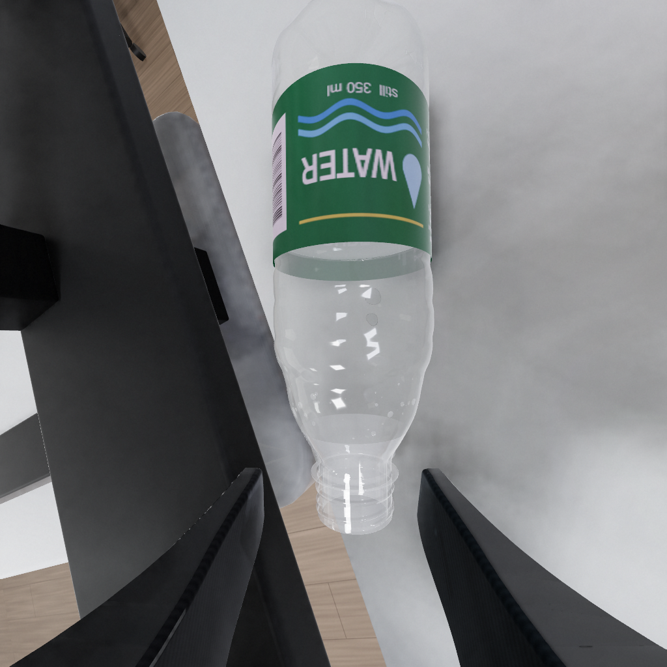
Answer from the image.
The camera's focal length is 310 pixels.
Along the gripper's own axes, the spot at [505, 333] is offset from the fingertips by 6.7cm right, 5.0cm up and 3.1cm forward.
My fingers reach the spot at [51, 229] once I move 16.7cm left, 9.4cm up and 10.0cm forward.
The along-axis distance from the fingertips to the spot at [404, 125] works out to 1.8cm.
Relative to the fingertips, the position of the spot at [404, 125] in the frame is higher.
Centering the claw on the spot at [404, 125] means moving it 1.9cm right and 11.9cm up.
